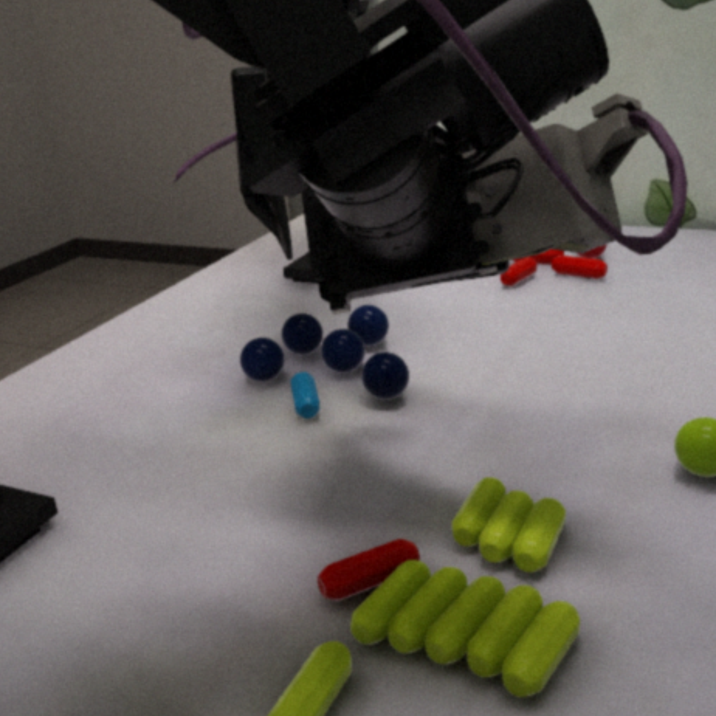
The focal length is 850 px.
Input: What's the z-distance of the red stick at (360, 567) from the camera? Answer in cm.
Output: 40.7 centimeters.
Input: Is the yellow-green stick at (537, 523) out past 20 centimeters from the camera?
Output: Yes.
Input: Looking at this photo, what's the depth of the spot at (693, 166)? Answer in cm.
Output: 93.8 centimeters.
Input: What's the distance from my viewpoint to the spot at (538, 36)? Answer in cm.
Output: 32.1 centimeters.
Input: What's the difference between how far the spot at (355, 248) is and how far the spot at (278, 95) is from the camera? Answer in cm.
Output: 12.1 centimeters.
